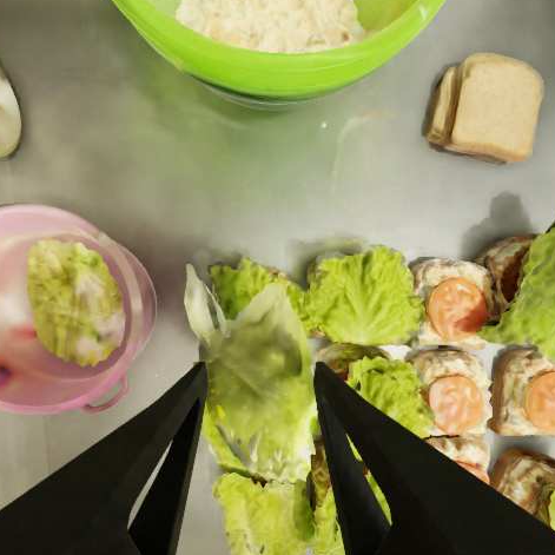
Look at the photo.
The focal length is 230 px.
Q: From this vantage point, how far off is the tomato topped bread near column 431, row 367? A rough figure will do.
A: approx. 0.24 m
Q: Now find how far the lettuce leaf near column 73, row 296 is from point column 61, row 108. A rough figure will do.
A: approx. 0.20 m
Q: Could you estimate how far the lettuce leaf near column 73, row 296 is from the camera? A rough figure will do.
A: approx. 0.22 m
